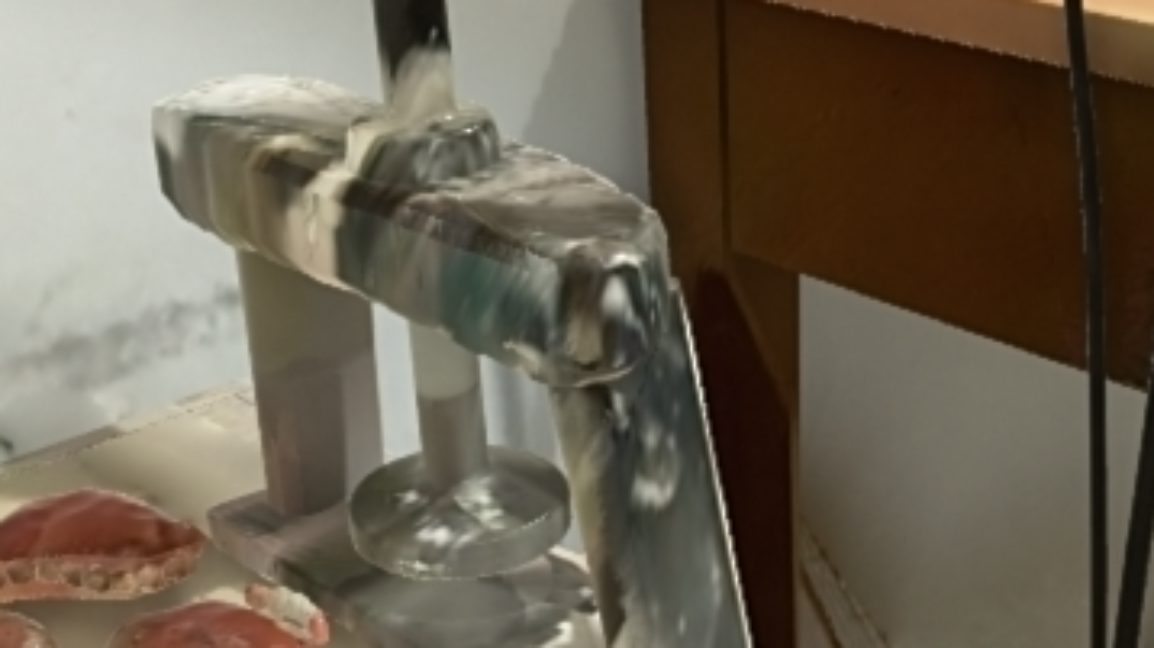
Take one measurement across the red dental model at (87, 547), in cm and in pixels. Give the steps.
Actual size ~ 3.1 cm
Endpoints: (86, 490), (89, 599)
Apparent size = sqrt((89 - 86)**2 + (599 - 490)**2) = 109 px
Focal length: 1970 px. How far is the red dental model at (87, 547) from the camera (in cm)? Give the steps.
Depth = focal length * actual size / apparent size = 1970 * 3.1 / 109 = 56.0 cm
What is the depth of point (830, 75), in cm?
71.9
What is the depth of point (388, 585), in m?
0.534
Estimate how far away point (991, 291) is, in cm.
69.7
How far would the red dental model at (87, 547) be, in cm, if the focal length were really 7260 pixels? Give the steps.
Depth = focal length * actual size / apparent size = 7260 * 3.1 / 109 = 206.5 cm
